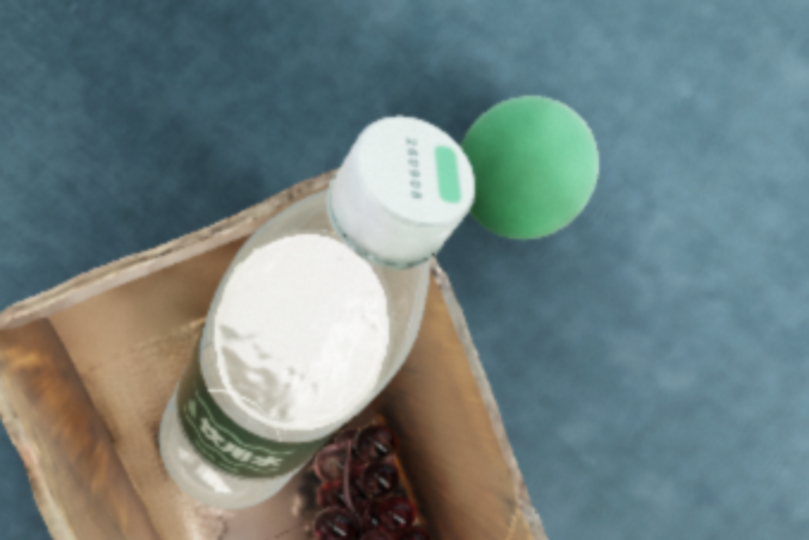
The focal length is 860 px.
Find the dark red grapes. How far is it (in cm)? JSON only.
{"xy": [368, 481], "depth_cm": 40.3}
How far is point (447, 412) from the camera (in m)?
0.311
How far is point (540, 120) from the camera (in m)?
0.370
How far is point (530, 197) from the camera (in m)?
0.374
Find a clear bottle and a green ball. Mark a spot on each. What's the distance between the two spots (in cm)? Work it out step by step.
Clear bottle: pixel (232, 440), depth ≈ 31.0 cm
Green ball: pixel (542, 194), depth ≈ 37.3 cm
Gap across the image ≈ 16.4 cm
Depth gap = 37.3 - 31.0 = 6.3 cm
Distance = √(gap across the image² + depth gap²) = √(16.4² + 6.3²) = 17.6 cm
